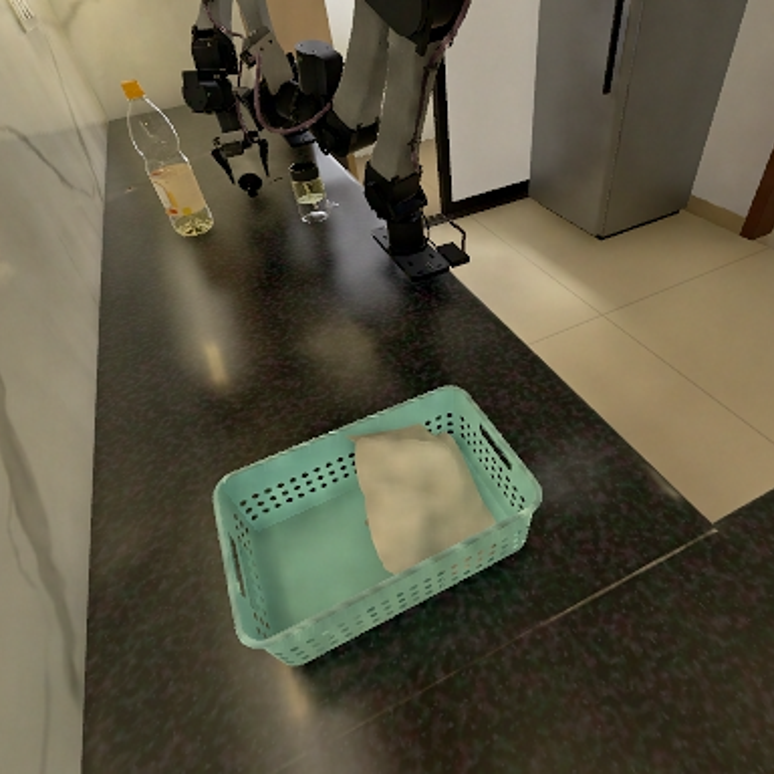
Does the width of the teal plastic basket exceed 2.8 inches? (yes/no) Yes
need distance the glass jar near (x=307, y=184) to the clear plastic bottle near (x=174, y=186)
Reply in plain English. Roughly 10.2 inches.
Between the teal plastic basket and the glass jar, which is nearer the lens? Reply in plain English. Looks like the teal plastic basket.
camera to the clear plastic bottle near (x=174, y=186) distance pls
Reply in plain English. Approximately 37.3 inches.
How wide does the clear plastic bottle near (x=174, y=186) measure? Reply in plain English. I'd put it at 3.0 inches.
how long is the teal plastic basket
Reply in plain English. It comes to about 10.5 inches.
